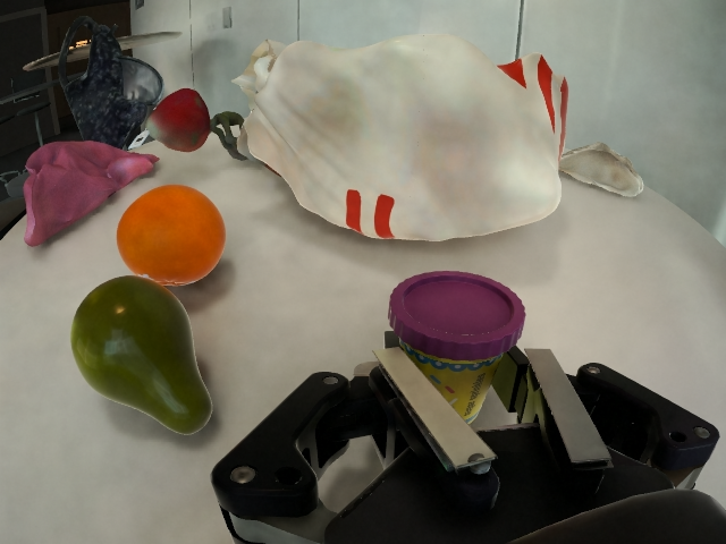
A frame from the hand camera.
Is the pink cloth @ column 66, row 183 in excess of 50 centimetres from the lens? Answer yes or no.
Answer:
no
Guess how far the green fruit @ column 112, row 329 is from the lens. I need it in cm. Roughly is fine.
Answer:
13 centimetres
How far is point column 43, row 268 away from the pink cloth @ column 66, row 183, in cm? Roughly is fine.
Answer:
10 centimetres
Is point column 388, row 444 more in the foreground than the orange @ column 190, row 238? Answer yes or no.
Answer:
yes
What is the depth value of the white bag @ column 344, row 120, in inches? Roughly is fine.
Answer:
9 inches
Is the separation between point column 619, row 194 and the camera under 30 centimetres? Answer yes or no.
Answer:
no
